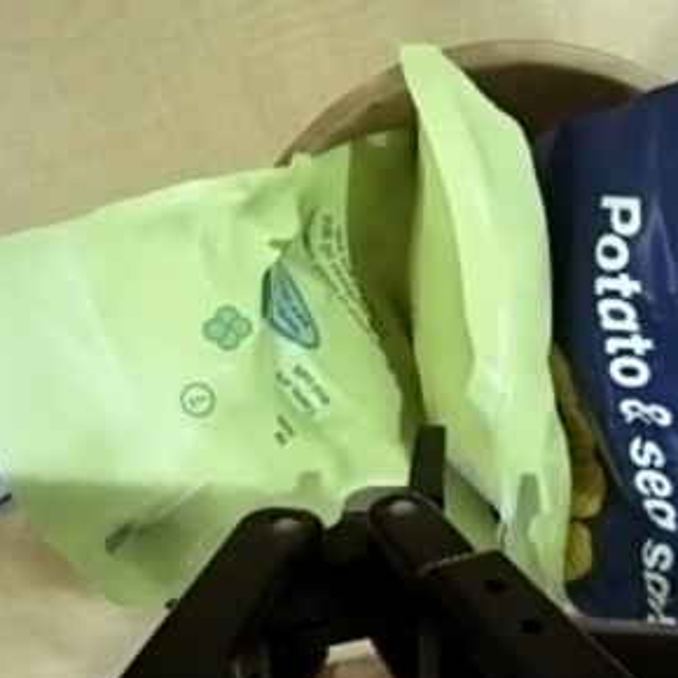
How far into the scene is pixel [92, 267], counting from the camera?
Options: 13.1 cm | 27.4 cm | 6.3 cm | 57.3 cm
27.4 cm
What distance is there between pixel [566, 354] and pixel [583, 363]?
1.1 cm
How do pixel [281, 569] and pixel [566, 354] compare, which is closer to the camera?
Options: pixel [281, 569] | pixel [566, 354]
pixel [281, 569]
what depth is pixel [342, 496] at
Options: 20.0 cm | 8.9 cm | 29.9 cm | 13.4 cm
29.9 cm
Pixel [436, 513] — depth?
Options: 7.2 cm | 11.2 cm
11.2 cm
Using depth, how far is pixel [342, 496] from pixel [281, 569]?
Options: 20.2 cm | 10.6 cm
20.2 cm
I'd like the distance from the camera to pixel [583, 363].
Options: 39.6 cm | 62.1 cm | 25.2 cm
25.2 cm
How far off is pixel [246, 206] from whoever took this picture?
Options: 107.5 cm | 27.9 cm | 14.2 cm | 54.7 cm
27.9 cm
